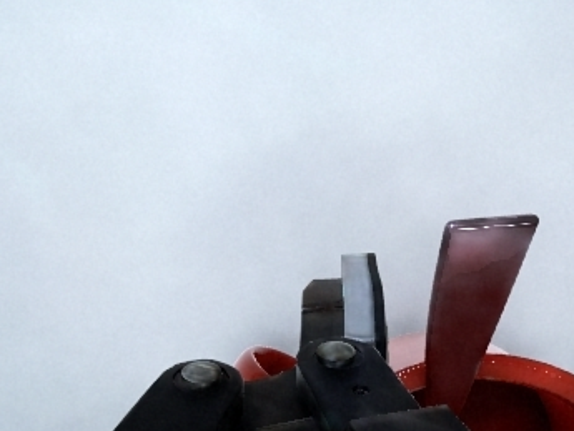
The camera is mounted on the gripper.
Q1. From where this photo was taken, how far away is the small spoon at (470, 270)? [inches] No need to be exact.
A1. 6 in

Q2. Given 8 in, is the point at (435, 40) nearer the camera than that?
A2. No

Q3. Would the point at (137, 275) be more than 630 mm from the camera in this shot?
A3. No

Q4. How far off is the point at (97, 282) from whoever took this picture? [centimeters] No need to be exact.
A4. 28 cm

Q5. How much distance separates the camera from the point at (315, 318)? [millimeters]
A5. 142 mm

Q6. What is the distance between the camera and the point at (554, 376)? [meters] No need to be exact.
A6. 0.19 m

